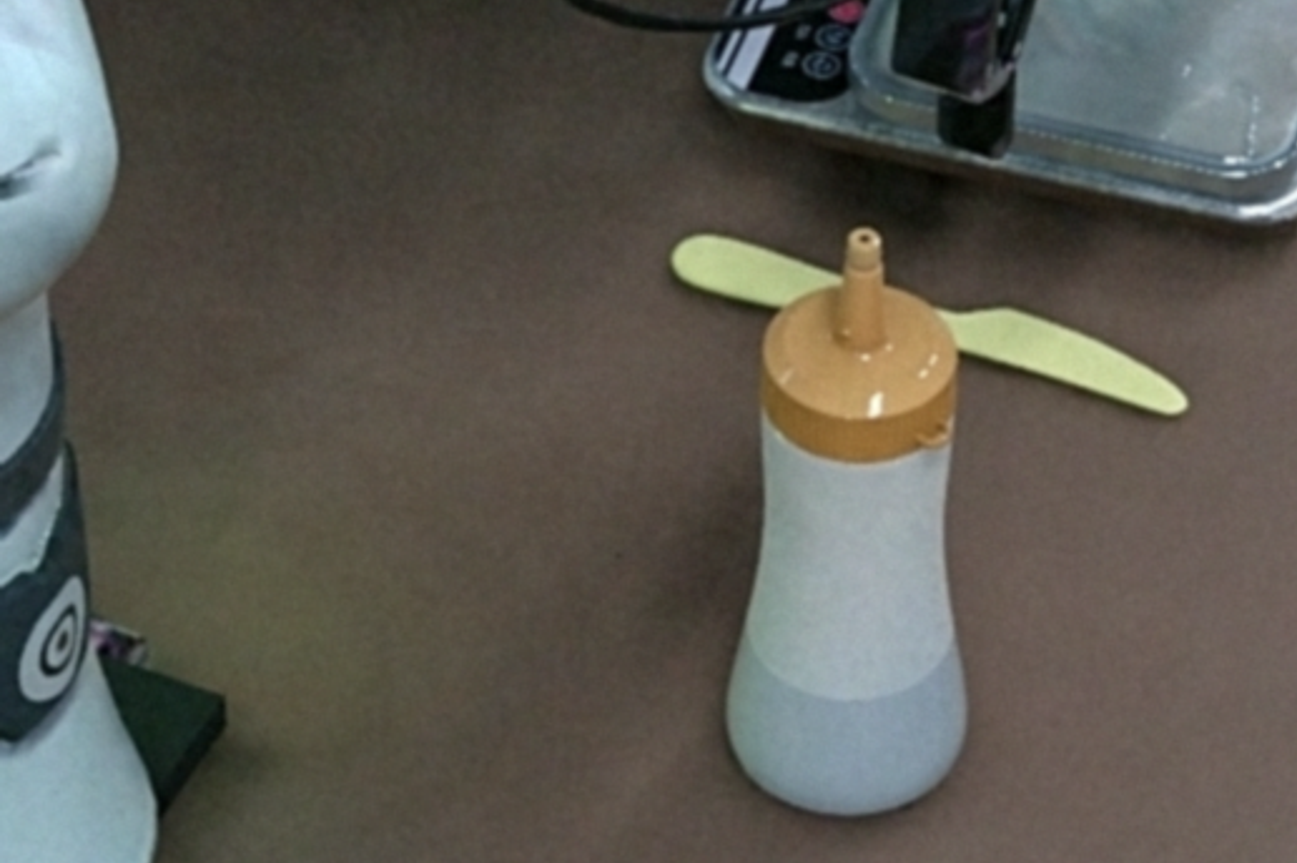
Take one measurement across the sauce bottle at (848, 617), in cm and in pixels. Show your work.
Physical size: about 5.9 cm
Endpoints: (750, 605), (955, 631)
Size in pixels = sqrt((955 - 750)^2 + (631 - 605)^2) = 207 px
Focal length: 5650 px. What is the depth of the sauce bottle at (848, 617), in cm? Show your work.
Depth = focal length * physical size / size in pixels = 5650 * 5.9 / 207 = 161.0 cm
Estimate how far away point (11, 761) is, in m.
1.495
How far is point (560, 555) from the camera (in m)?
1.692
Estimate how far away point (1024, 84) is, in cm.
179.8
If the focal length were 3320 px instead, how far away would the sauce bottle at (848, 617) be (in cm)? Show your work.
Depth = focal length * physical size / size in pixels = 3320 * 5.9 / 207 = 94.6 cm
